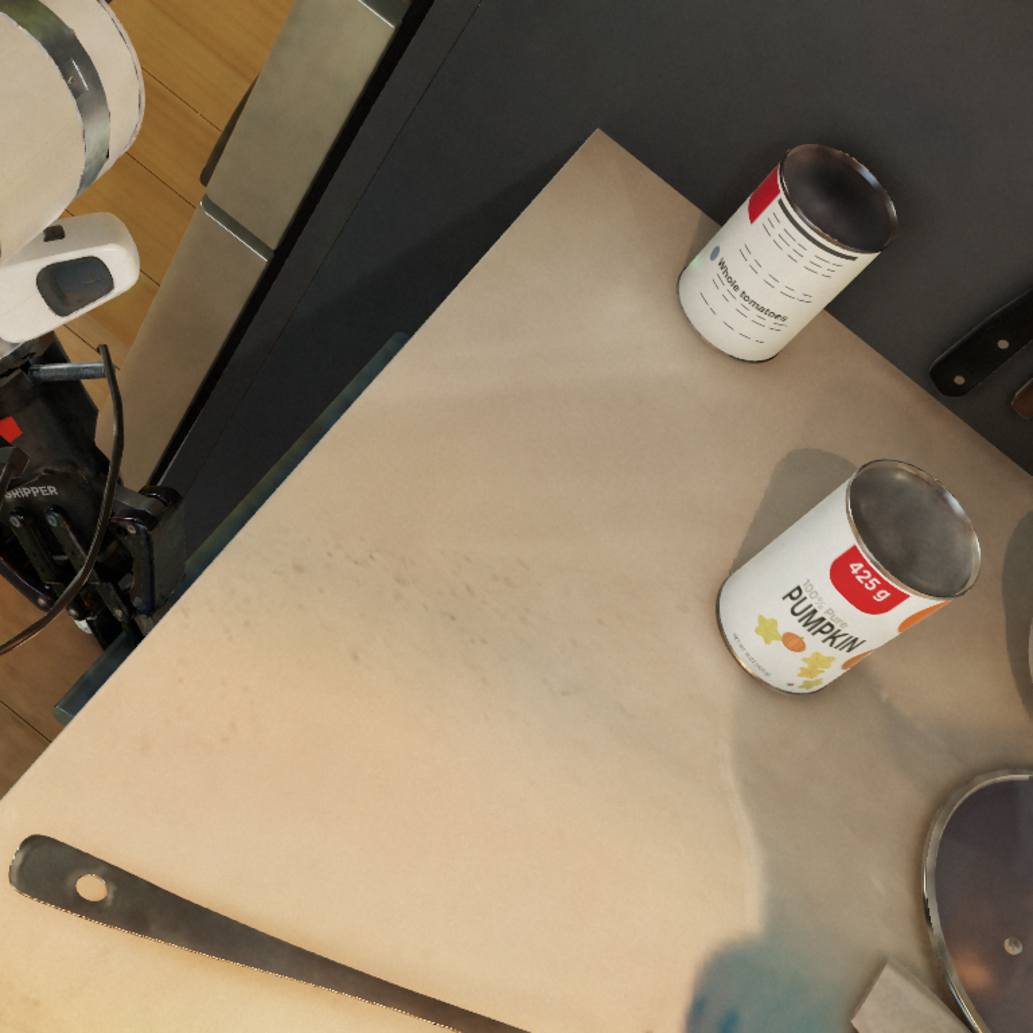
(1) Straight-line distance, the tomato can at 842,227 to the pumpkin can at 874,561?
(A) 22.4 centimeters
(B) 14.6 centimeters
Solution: A
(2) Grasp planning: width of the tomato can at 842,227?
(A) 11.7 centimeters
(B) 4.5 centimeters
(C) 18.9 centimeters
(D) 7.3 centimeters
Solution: D
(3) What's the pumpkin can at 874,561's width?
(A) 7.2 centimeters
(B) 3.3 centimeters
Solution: A
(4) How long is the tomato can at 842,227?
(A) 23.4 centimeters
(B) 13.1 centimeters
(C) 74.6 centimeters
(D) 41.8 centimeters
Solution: B
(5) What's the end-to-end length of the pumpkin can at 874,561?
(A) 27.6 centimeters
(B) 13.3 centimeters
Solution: B
